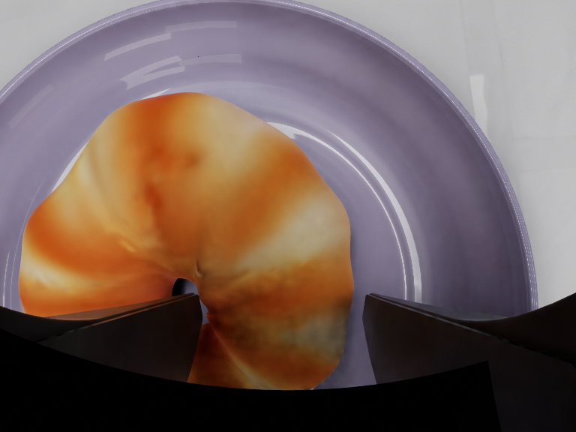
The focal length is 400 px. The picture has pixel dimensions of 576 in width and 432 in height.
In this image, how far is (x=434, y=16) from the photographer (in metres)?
0.157

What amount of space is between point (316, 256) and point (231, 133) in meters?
0.043

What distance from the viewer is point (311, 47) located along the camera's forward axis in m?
0.140

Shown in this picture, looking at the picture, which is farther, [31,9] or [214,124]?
[31,9]

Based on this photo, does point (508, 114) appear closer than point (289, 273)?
No

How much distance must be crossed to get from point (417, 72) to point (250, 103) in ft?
0.203

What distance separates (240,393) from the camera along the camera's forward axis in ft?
0.055

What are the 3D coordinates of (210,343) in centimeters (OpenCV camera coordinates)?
(-2.6, 4.3, 13.5)

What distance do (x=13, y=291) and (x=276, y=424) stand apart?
0.171 meters

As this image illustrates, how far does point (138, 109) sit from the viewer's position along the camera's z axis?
0.373 ft

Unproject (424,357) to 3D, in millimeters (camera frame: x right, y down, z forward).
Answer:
(26, 27, 77)

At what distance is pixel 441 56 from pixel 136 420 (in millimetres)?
167

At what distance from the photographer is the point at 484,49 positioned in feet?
0.504

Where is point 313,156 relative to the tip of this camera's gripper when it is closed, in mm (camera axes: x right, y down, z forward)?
(11, -51, 23)

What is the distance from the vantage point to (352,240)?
148 millimetres

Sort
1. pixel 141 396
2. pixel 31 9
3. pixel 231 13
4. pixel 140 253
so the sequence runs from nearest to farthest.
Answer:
pixel 141 396, pixel 140 253, pixel 231 13, pixel 31 9

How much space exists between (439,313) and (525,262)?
61 millimetres

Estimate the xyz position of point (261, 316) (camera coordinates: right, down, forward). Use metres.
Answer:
(-0.008, 0.029, 0.115)

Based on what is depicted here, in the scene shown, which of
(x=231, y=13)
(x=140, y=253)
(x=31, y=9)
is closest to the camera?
(x=140, y=253)

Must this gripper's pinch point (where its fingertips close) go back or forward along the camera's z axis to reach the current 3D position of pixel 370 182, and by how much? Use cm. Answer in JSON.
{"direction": "forward", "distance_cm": 1.9}

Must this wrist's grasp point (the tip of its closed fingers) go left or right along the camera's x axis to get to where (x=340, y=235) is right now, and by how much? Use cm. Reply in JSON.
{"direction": "right", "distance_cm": 1.8}

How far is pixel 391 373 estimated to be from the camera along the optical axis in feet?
0.325

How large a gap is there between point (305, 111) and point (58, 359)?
5.70 inches

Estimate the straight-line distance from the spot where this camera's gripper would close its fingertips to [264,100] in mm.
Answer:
77

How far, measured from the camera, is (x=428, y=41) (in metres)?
0.156

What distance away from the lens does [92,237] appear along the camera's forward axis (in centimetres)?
11.0

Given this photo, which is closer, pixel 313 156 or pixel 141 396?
pixel 141 396
